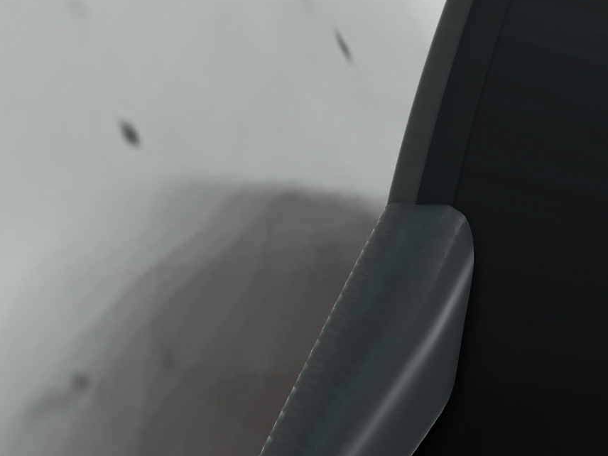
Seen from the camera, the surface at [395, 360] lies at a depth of 0.10 m.
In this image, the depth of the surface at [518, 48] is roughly 0.11 m.
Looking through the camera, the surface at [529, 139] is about 0.11 m away.
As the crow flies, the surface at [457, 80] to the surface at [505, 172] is 0.01 m.
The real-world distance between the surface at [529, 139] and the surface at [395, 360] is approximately 0.03 m.
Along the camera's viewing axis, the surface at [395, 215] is 0.11 m out.
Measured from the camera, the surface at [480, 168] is 0.11 m away.
